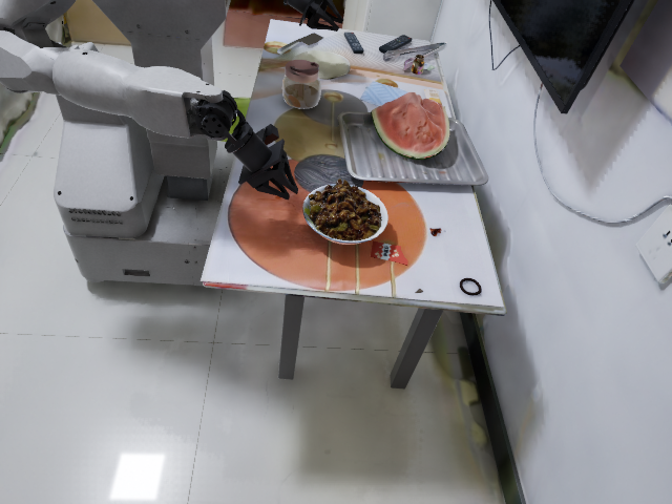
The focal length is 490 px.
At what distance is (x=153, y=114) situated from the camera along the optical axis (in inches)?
34.29

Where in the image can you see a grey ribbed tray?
(465, 166)

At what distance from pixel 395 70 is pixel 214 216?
75.4 centimetres

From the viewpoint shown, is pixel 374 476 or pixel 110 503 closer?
pixel 110 503

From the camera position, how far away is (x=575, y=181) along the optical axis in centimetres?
106.5

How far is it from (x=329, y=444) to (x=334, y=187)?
0.689 meters

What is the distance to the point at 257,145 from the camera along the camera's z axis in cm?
90.5

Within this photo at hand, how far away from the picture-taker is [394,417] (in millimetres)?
1372

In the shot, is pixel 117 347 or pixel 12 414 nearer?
pixel 12 414

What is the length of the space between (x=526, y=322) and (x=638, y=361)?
1.276ft

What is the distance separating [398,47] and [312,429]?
1279 millimetres

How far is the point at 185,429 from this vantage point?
4.177ft

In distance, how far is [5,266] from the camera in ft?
5.069

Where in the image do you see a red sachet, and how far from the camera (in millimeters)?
(395, 253), 1037 millimeters

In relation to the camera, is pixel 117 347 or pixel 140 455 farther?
pixel 117 347

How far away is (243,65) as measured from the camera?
2.602 metres

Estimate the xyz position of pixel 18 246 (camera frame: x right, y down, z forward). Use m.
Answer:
(-1.038, -0.019, 1.604)

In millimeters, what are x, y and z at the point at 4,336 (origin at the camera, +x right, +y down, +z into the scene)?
(-934, 238, 1384)

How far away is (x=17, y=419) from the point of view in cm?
123.7
